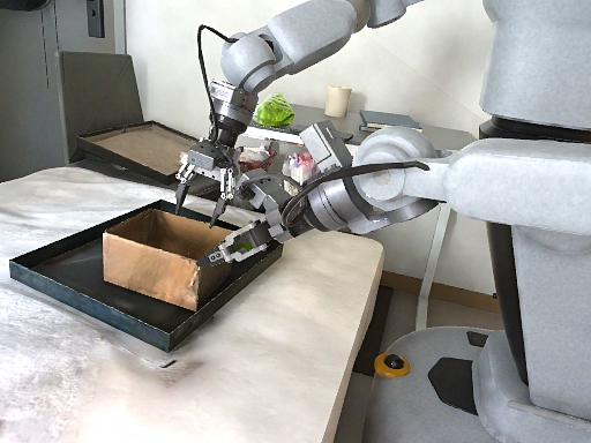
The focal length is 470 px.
Would you say the shallow rectangular box at x=135, y=145 lies more than 300 cm from where the camera is?
A. Yes
B. No
B

Would you say the mug at x=338, y=107 lies more than 300 cm from where the camera is?
A. Yes
B. No
B

Would you say pixel x=164, y=184 lies more than 100 cm from where the camera is?
A. No
B. Yes
B

Would you say pixel x=293, y=212 lies more than 100 cm from where the camera is?
A. Yes
B. No
B

Would you say pixel x=472, y=151 lies more than 26 cm from where the camera is?
A. No
B. Yes
B

Would you say pixel x=540, y=291 lies more than 40 cm from where the camera is?
A. Yes
B. No
A

Measure the shallow rectangular box at x=135, y=145 to pixel x=540, y=291, straight line.
A. 43.2 cm
B. 24.7 cm
C. 75.4 cm
D. 131.5 cm
D

